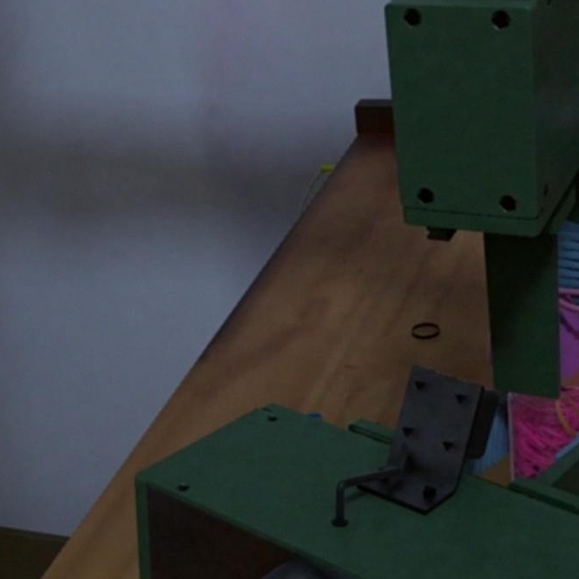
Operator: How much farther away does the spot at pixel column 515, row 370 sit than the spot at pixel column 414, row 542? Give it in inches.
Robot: 3 inches
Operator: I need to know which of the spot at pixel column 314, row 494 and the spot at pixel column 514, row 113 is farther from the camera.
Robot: The spot at pixel column 314, row 494
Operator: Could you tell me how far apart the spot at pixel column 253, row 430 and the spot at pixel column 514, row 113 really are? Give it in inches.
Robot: 6 inches
